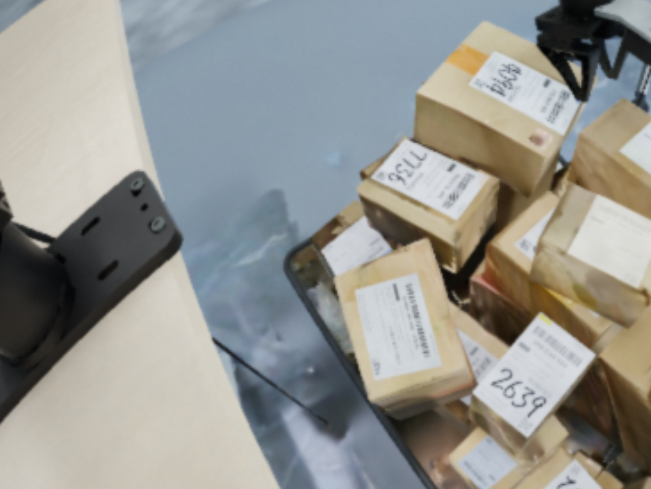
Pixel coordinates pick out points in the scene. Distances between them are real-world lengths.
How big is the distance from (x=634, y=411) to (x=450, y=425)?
0.950 ft

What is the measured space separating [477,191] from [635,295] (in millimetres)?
230

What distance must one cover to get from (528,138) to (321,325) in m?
0.466

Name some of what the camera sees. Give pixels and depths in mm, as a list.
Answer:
- parcel (421, 204): 584 mm

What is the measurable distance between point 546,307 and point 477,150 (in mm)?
204

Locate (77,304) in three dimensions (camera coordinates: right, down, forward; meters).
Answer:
(-0.139, 0.027, 0.257)

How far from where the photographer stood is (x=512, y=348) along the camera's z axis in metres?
0.492

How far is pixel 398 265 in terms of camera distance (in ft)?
1.665

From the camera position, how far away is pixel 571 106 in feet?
1.742

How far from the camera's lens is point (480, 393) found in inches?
18.57

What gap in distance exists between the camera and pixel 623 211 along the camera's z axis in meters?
0.439

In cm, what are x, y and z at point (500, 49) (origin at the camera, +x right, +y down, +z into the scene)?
(20.7, -25.7, 58.4)

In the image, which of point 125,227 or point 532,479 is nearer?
point 125,227

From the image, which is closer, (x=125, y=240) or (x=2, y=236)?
(x=2, y=236)

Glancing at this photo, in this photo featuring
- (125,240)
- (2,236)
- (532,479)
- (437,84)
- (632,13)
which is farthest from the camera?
(437,84)

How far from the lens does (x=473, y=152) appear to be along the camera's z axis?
0.580 meters

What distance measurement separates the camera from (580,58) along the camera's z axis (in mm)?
422

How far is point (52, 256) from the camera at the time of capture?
269mm
